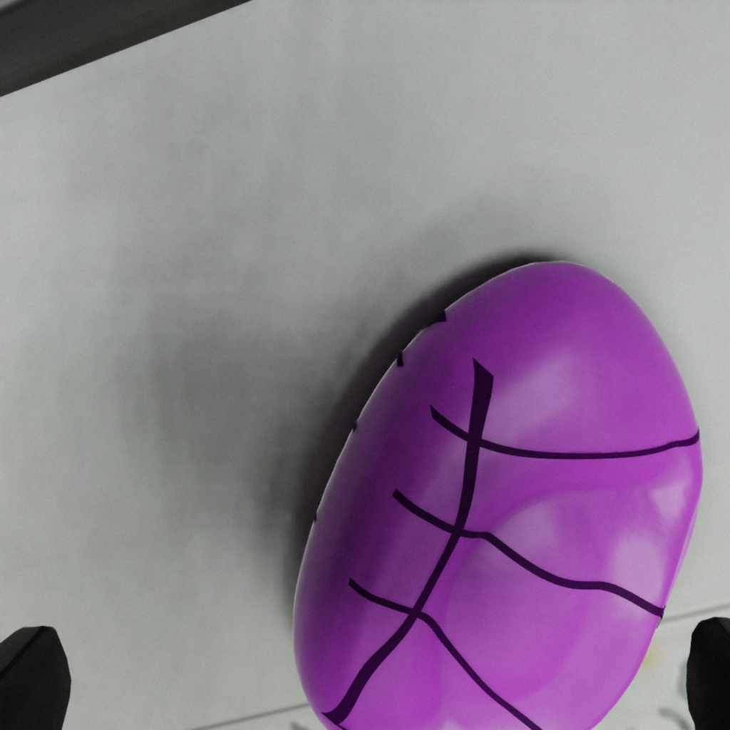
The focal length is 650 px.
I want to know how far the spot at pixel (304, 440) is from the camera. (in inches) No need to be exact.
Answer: Approximately 8 in.
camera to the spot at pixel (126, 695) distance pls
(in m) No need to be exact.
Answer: The spot at pixel (126, 695) sits about 0.25 m away.
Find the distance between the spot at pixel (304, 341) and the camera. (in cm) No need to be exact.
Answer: I'd estimate 20 cm.
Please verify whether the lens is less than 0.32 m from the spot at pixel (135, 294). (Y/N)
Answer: Y
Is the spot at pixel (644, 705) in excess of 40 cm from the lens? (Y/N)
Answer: N
